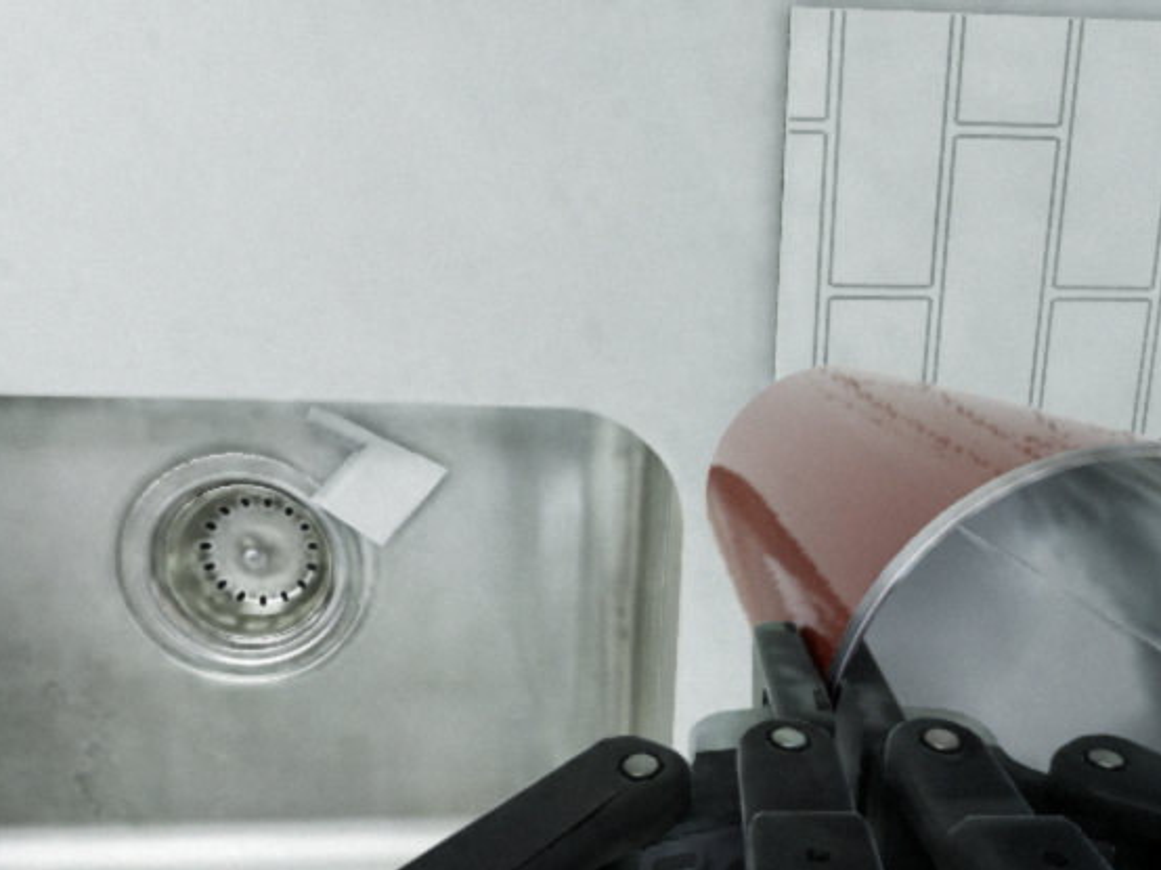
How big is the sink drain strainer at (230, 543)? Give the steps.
Actual size: about 8.0 cm
Edge pixels: (188, 501), (307, 620)
Size in pixels = sqrt((307 - 188)^2 + (620 - 501)^2) = 168 px
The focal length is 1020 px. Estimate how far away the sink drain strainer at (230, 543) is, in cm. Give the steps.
Distance = focal length * actual size / size in pixels = 1020 * 8.0 / 168 = 48.6 cm
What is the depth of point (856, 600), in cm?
14.8
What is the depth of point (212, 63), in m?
0.292
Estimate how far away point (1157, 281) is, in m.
0.331
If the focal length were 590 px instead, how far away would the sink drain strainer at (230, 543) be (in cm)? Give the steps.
Distance = focal length * actual size / size in pixels = 590 * 8.0 / 168 = 28.1 cm
